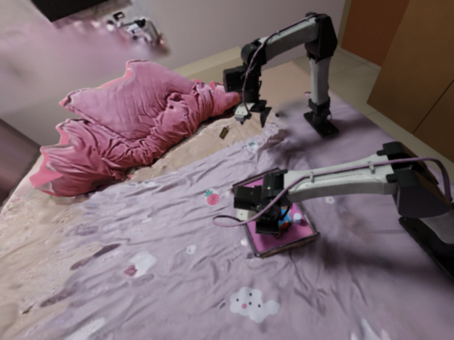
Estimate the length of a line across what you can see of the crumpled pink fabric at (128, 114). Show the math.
Actual size ≈ 102.0 cm
Endpoints: (30, 183), (184, 76)
Size in the image = sqrt((184 - 30)^2 + (183 - 76)^2) = 188 px
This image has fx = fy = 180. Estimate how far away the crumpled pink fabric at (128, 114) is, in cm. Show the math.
Depth = focal length * actual size / size in the image = 180 * 102.0 / 188 = 97.7 cm
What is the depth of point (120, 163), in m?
0.994
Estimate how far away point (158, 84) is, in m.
1.137
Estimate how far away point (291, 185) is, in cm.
36.8
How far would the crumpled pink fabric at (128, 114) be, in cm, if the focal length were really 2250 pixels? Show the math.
Depth = focal length * actual size / size in the image = 2250 * 102.0 / 188 = 1220.7 cm
